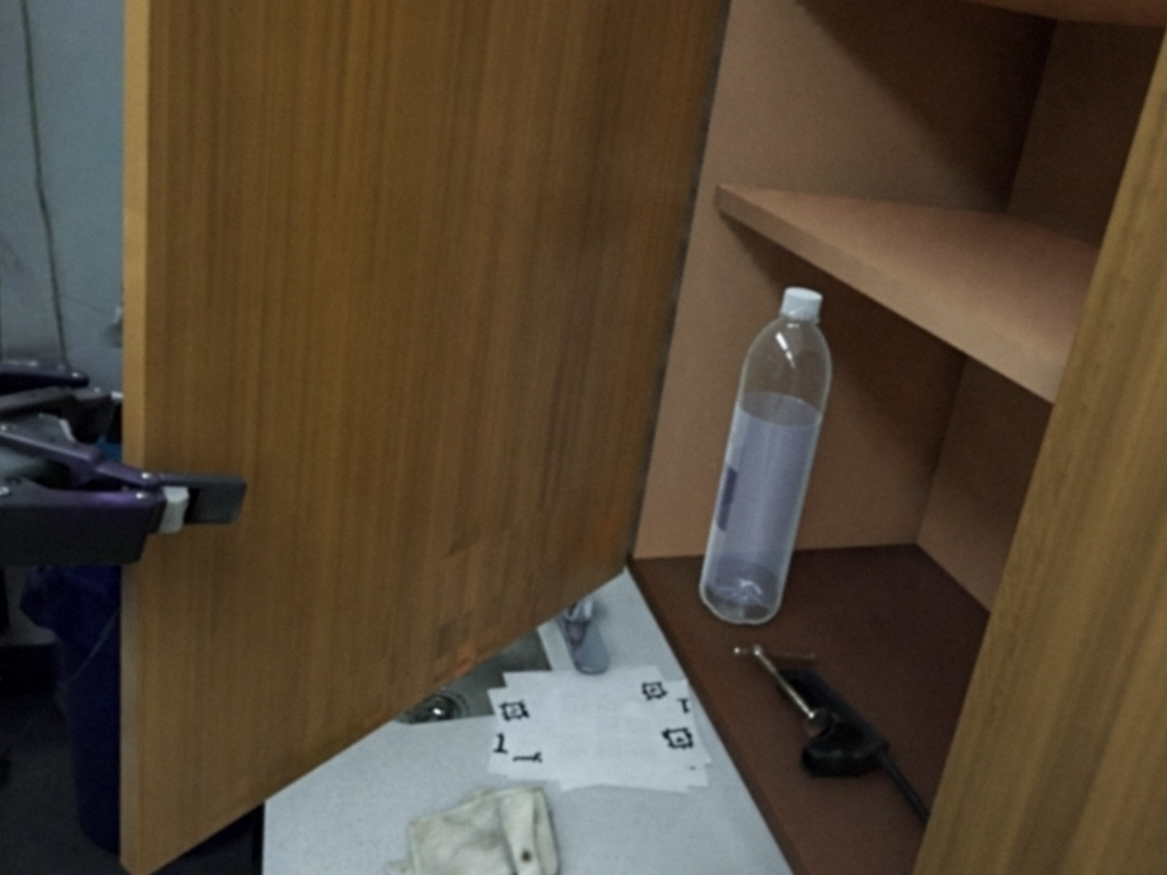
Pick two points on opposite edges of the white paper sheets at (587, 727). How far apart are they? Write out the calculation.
True span ~ 29.4 cm
Edges: (498, 727), (696, 729)
Span in pixels = sqrt((696 - 498)**2 + (729 - 727)**2) = 198 px
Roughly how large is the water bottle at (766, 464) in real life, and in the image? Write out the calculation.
True span ~ 26.8 cm
Edges: (733, 622), (798, 319)
Span in pixels = sqrt((798 - 733)**2 + (622 - 319)**2) = 310 px
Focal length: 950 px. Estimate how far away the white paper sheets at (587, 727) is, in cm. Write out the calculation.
Distance = focal length * true span / span in pixels = 950 * 29.4 / 198 = 141.1 cm
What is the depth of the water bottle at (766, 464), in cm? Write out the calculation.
Distance = focal length * true span / span in pixels = 950 * 26.8 / 310 = 82.1 cm
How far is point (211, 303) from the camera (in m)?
0.46
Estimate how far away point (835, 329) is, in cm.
88.4
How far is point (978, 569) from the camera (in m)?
0.92
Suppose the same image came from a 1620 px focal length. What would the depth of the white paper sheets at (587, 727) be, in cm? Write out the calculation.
Distance = focal length * true span / span in pixels = 1620 * 29.4 / 198 = 240.5 cm
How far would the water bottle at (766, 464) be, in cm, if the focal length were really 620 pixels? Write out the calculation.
Distance = focal length * true span / span in pixels = 620 * 26.8 / 310 = 53.6 cm
